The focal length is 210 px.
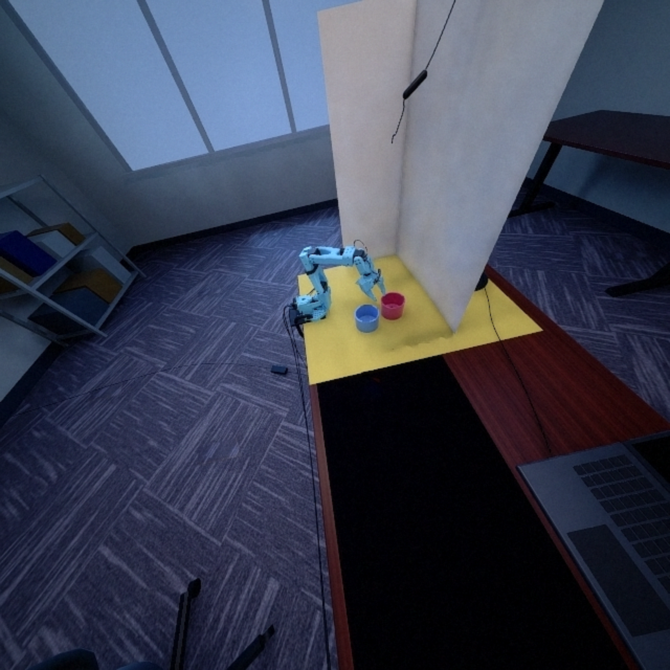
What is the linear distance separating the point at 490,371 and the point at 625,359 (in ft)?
4.755

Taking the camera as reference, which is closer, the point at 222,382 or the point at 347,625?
the point at 347,625

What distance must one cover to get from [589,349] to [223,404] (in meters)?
2.379

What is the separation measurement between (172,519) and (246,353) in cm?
101.8

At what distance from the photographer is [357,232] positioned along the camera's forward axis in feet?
2.818

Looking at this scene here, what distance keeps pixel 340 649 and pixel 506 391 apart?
0.593 m

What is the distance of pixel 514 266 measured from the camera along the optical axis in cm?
185.9

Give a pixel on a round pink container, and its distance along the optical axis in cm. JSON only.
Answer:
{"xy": [389, 314], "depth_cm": 71.7}

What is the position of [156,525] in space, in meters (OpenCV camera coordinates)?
(-0.917, 0.976, 1.093)

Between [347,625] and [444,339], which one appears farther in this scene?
[444,339]

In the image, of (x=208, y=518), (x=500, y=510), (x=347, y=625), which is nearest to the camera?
(x=347, y=625)

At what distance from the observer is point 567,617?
12.86 inches

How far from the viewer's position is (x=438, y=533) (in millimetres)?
403

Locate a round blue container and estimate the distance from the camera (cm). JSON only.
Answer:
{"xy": [367, 317], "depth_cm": 75.5}

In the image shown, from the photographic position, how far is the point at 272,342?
1732 millimetres

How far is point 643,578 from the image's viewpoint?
0.330m

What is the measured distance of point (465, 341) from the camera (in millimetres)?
644

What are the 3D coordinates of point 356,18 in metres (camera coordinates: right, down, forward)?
(0.049, -0.717, 0.482)

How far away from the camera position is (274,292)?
213.4 cm
